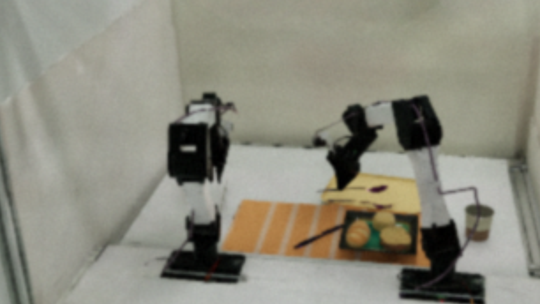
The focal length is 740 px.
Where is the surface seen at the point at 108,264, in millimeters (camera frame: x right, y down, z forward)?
(-429, 298, 1975)

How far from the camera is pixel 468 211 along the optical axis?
2040 millimetres

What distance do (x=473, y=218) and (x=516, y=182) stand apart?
1.487ft

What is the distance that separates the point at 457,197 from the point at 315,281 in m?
0.624

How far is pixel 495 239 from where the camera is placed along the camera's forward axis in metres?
2.027

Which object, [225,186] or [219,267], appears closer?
[219,267]

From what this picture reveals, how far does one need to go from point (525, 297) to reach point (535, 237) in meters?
0.342

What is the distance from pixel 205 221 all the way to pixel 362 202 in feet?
1.793

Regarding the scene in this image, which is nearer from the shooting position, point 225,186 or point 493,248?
point 493,248

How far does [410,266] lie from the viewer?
1924 mm

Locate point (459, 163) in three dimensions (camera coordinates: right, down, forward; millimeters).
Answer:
(631, 38, 2458)

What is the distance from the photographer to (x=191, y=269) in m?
1.940

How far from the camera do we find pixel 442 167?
8.001 ft

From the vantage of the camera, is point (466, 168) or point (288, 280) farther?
point (466, 168)

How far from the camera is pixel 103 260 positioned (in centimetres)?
199.1

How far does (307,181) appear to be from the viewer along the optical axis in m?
2.377

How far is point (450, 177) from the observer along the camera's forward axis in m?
2.368

